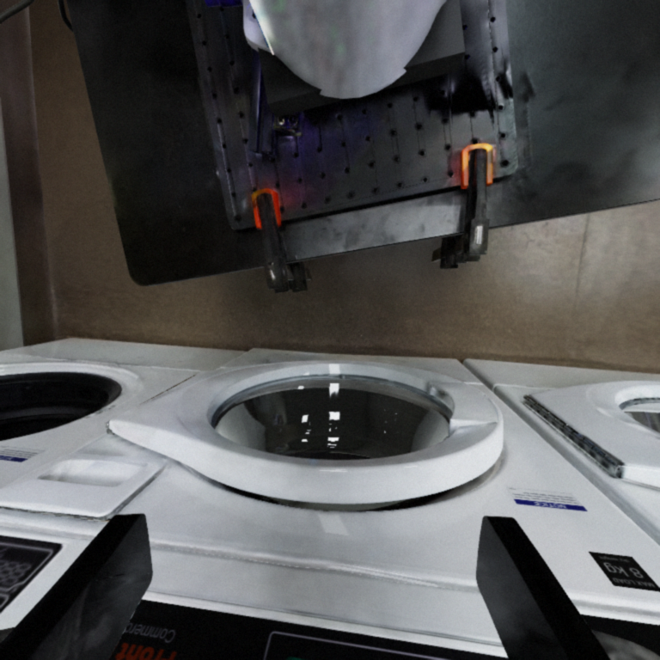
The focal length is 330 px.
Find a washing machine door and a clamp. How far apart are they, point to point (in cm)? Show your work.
Washing machine door: pixel (323, 452), depth ≈ 72.7 cm
Clamp: pixel (473, 234), depth ≈ 30.8 cm
Gap across the image ≈ 38.8 cm
Depth gap = 72.7 − 30.8 = 41.9 cm
Distance = √(gap across the image² + depth gap²) = √(38.8² + 41.9²) = 57.1 cm
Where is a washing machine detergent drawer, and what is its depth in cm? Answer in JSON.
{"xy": [108, 485], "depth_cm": 39.3}
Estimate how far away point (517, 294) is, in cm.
104.8
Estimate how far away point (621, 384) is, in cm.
69.8
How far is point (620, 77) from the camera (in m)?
0.310
